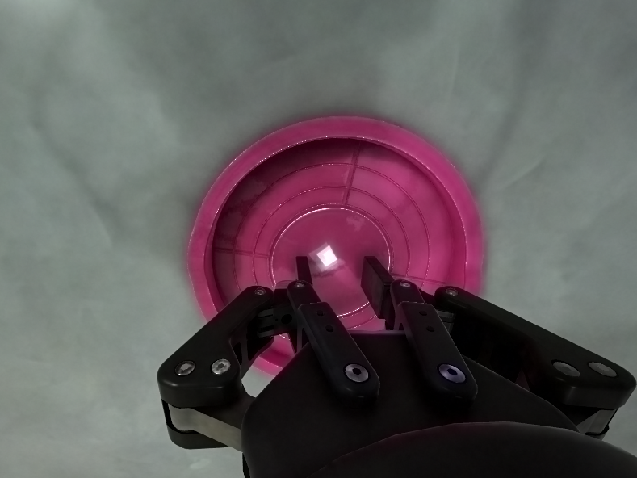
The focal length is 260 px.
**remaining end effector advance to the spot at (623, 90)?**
0.3 inches

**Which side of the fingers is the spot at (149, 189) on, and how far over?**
left 4.6 inches

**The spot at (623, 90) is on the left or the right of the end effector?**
right

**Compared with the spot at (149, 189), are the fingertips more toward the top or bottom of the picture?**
bottom

